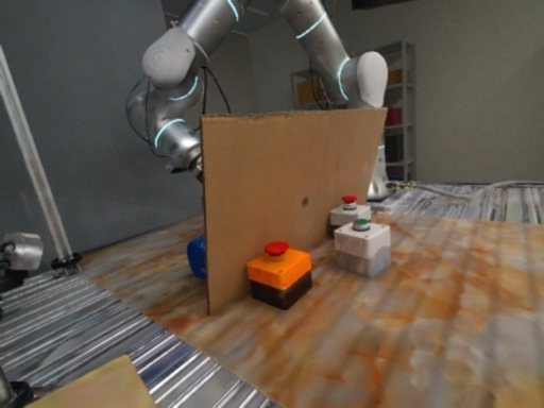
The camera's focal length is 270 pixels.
Prompt: How far back from the spot at (228,383) is the spot at (472,273) along the optical axis? Answer in millimetres. Use a full sentence.
Response: The depth gap between the spot at (228,383) and the farther spot at (472,273) is 133 millimeters.

Prompt: Depth-wise, the spot at (182,188) or the orange box located at (291,271): which comes first? Use a full sentence.
Response: Of the spot at (182,188) and the orange box located at (291,271), the camera is closer to the orange box located at (291,271).

Prompt: Is it the case that the spot at (43,235) lies farther from the camera than the brown divider located at (251,180)?
Response: Yes

Prompt: Note to self: check how much farther the spot at (179,189) is from the camera than the spot at (302,242). Answer in millimetres. Use a full sentence.
Response: Depth-wise, the spot at (179,189) exceeds the spot at (302,242) by 427 millimeters.

Prompt: How far does the camera sit from the spot at (33,149)? Answer in millimetres. Use a full sentence.
Response: The distance between the camera and the spot at (33,149) comes out to 592 millimeters.

